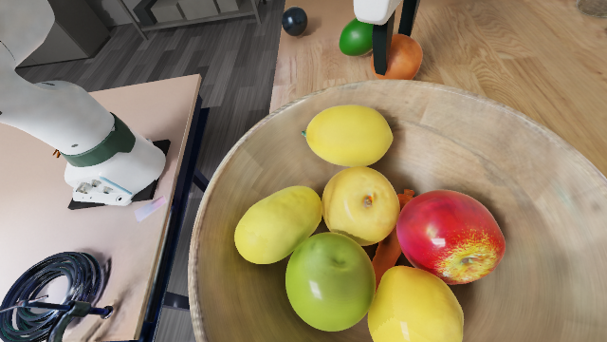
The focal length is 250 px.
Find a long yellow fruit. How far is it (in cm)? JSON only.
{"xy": [257, 241], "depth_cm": 20.3}
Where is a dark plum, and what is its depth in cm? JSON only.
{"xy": [293, 13], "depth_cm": 52.2}
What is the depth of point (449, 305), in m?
0.170
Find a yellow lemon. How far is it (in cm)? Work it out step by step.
Position in the image: (356, 124)
Endpoints: (324, 110), (375, 161)
Apparent span = √((375 − 324)² + (161 − 110)²) = 72 px
True span ≈ 7.3 cm
Depth = focal length × true span ÷ apparent span = 250 × 7.3 ÷ 72 = 25.3 cm
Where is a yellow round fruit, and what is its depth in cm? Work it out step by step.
Position in the image: (361, 201)
Endpoints: (324, 188), (397, 221)
Apparent span = √((397 − 324)² + (221 − 188)²) = 80 px
True span ≈ 7.5 cm
Depth = focal length × true span ÷ apparent span = 250 × 7.5 ÷ 80 = 23.4 cm
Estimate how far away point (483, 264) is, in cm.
19.2
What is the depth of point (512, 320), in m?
0.188
